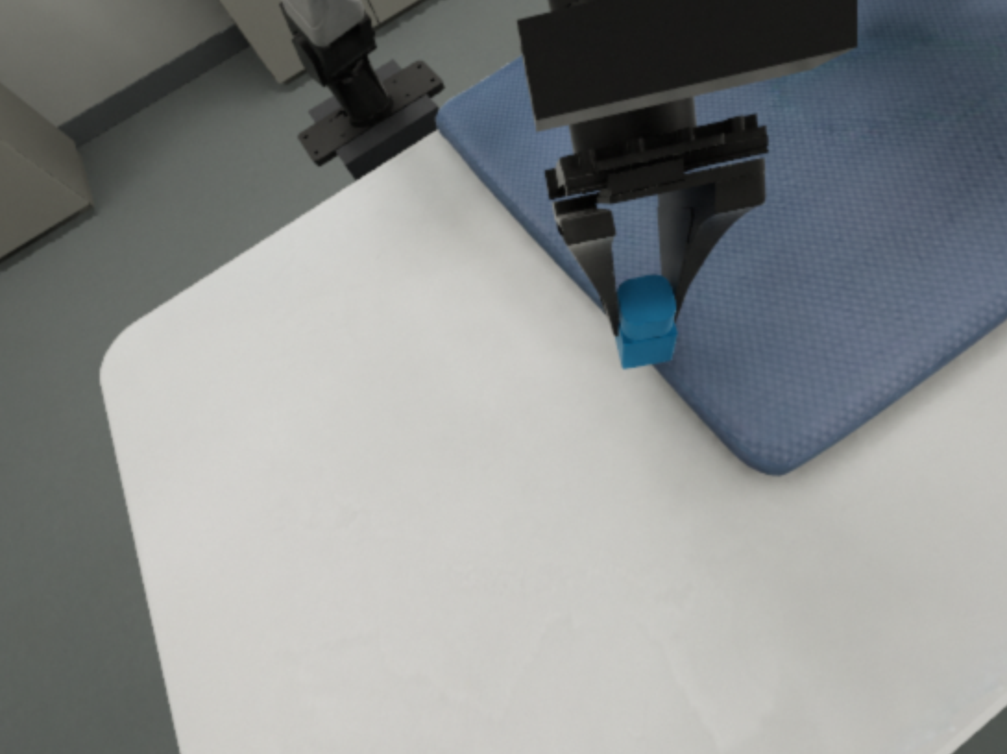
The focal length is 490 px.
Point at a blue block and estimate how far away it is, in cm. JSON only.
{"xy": [638, 342], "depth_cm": 28.5}
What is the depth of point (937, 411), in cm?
30.9
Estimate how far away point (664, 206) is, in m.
0.276
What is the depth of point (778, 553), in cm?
29.4
